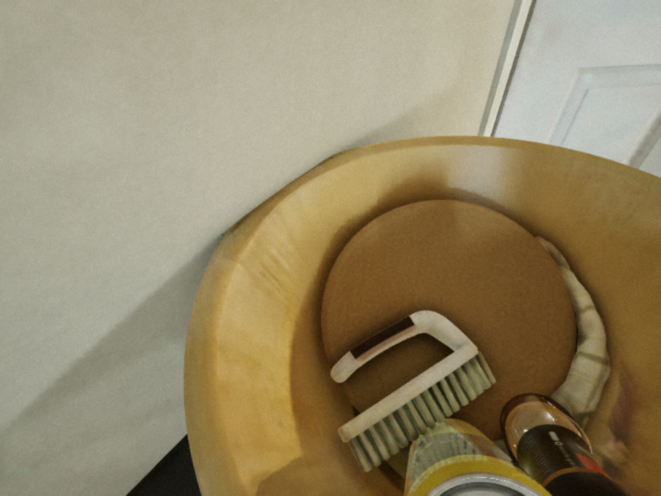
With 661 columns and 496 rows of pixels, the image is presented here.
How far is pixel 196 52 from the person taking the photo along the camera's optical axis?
0.15 meters

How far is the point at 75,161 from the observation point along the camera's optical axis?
13.5 centimetres

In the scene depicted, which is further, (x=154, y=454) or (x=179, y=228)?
(x=154, y=454)

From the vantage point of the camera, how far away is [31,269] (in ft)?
0.46

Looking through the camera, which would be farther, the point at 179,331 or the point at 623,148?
the point at 623,148

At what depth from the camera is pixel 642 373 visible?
214 mm

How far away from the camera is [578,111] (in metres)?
0.65

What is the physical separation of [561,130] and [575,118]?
3.0 cm

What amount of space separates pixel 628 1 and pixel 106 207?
761mm

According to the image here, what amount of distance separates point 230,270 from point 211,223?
33mm

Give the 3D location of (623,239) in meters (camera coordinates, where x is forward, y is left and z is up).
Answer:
(0.232, -0.200, 0.006)

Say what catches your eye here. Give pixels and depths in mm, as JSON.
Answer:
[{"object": "off-white cloth", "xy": [588, 320], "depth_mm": 239}, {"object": "scrub brush", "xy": [464, 375], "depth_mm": 211}]

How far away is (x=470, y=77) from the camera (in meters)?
0.45

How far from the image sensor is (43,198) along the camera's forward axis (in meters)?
0.13

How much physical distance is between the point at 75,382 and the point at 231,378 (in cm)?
9.0

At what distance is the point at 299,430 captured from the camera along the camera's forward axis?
18.9 centimetres

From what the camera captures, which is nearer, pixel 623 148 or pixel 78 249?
pixel 78 249

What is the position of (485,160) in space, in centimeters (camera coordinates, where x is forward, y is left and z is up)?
(27.0, -12.4, 7.0)
